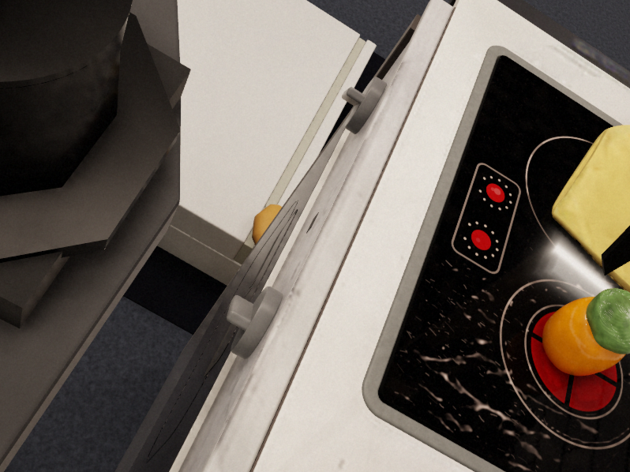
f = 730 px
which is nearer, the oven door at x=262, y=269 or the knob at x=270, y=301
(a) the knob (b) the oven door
(a)
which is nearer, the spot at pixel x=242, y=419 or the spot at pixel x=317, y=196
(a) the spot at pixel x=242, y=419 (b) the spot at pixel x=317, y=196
(a)
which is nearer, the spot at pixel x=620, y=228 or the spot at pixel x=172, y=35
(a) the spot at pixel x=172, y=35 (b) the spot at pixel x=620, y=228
(a)
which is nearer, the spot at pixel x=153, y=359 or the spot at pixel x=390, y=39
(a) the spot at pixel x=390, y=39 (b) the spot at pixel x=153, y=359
(b)
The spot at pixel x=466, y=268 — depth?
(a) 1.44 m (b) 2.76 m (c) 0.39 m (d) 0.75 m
(c)
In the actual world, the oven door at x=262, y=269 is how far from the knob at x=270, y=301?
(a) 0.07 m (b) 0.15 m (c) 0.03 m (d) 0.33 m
(b)
